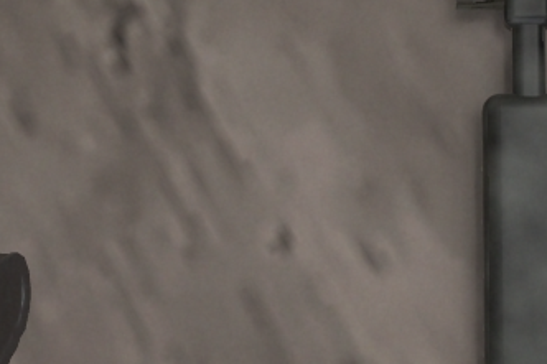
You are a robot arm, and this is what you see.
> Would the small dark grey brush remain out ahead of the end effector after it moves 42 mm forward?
yep
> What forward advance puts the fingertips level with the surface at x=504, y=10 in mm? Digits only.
97
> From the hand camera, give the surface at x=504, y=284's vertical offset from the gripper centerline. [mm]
38 down
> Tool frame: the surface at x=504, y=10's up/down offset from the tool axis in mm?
5 up
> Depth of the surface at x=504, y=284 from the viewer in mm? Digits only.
213
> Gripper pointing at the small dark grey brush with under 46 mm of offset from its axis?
yep
